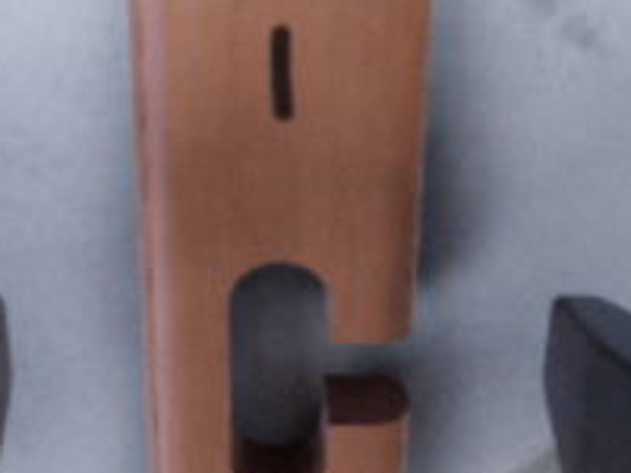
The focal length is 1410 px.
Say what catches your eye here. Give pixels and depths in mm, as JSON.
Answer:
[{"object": "brown slotted wooden stick", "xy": [313, 159], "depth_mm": 136}]

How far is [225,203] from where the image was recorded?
0.453ft

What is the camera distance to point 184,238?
140 mm

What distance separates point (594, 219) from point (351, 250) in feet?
0.092

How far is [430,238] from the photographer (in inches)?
5.97

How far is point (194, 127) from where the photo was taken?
13.4cm

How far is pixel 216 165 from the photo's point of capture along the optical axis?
0.136 meters

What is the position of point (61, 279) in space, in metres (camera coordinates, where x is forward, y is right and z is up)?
(0.152, -0.028, -0.005)

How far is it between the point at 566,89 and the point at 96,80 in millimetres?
48

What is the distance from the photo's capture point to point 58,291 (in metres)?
0.153

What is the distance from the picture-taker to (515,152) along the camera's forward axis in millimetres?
147

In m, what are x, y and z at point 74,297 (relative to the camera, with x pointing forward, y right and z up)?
(0.154, -0.026, -0.007)

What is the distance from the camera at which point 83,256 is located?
151mm
